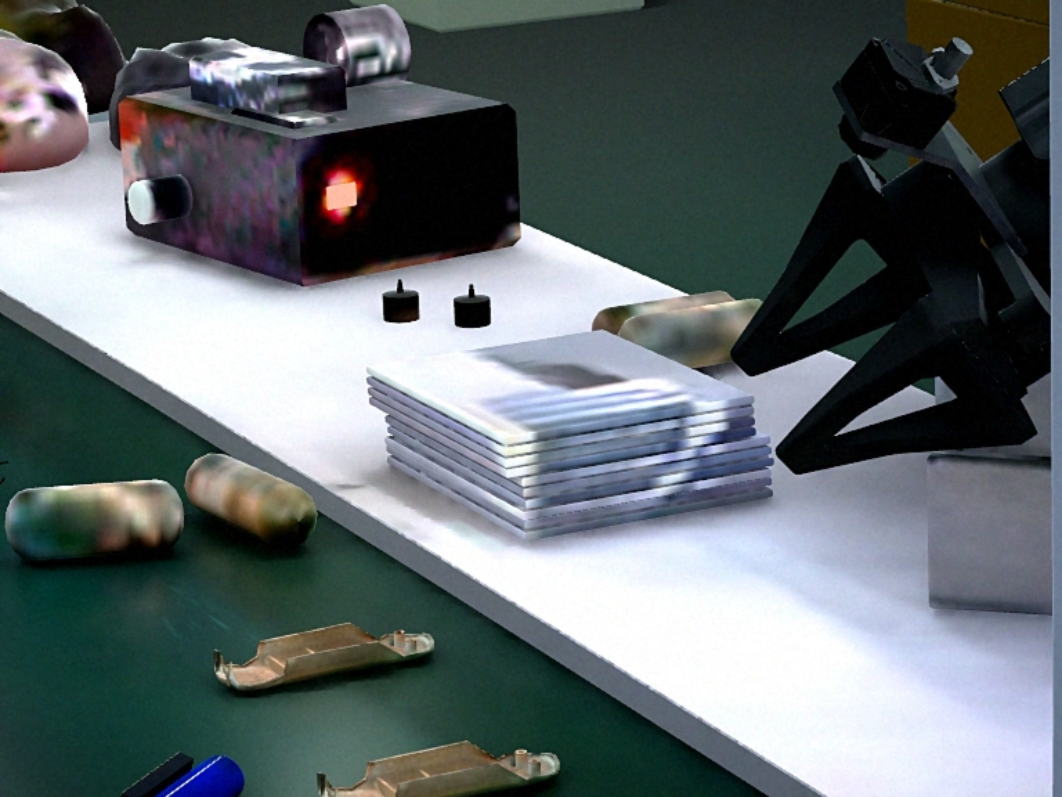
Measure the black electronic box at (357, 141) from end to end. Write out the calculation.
True size ≈ 23.2 cm
Endpoints: (124, 187), (515, 110)
Size in the image = √((515 − 124)² + (187 − 110)²) = 399 px
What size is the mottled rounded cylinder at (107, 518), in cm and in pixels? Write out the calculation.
True size ≈ 8.0 cm
Endpoints: (5, 526), (183, 513)
Size in the image = √((183 − 5)² + (526 − 513)²) = 178 px
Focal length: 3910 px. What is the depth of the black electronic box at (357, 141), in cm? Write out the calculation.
Distance from the camera = focal length × true size ÷ size in the image = 3910 × 23.2 ÷ 399 = 227.3 cm
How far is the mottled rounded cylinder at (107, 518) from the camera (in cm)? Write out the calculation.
Distance from the camera = focal length × true size ÷ size in the image = 3910 × 8.0 ÷ 178 = 175.7 cm
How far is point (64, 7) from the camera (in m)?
2.843
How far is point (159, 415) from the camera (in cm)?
200.8
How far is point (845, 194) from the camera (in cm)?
126.7
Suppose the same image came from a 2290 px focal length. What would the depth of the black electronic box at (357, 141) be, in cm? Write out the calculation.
Distance from the camera = focal length × true size ÷ size in the image = 2290 × 23.2 ÷ 399 = 133.2 cm
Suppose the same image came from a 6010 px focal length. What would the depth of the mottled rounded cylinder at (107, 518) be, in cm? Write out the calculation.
Distance from the camera = focal length × true size ÷ size in the image = 6010 × 8.0 ÷ 178 = 270.1 cm
